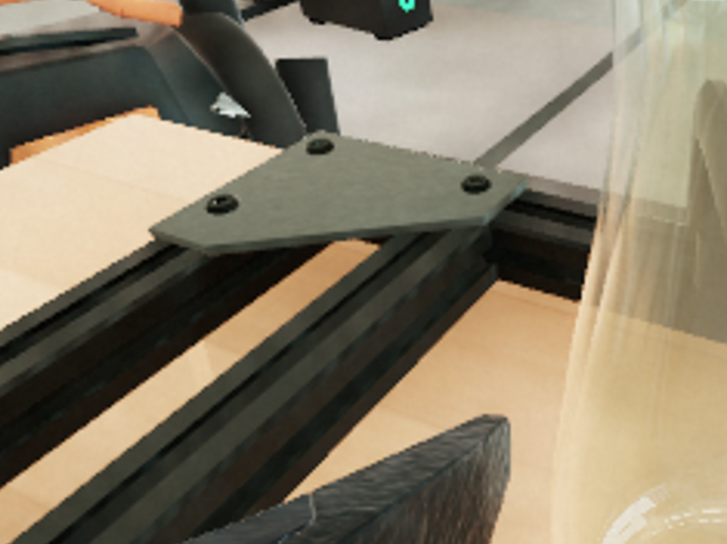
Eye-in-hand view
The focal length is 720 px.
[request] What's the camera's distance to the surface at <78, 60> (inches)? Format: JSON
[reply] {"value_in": 34.3}
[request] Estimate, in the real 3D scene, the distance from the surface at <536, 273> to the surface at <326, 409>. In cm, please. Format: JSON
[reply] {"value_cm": 6.2}
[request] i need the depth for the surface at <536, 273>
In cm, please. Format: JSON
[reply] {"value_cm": 18.8}
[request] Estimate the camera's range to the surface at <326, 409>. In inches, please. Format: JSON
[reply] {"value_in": 6.5}
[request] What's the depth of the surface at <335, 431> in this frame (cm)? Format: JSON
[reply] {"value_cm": 16.4}
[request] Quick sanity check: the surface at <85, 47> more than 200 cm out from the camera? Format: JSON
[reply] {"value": false}
